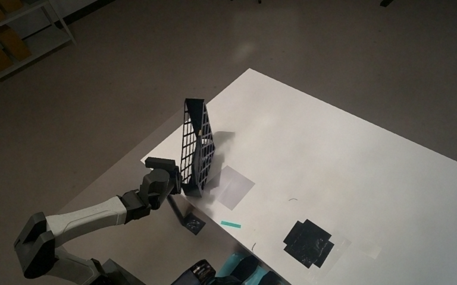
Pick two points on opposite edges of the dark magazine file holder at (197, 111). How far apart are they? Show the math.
Actual span ≈ 38.0 cm
Edge pixels: (195, 197), (201, 99)
Span in pixels = √((201 − 195)² + (197 − 99)²) = 98 px
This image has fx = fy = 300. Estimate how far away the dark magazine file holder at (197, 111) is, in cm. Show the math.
Depth = focal length × actual span / span in pixels = 300 × 38.0 / 98 = 116.3 cm
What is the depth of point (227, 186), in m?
1.19
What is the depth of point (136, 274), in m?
1.76
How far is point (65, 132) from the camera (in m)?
2.56
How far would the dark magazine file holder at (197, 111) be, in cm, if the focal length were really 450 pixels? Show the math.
Depth = focal length × actual span / span in pixels = 450 × 38.0 / 98 = 174.5 cm
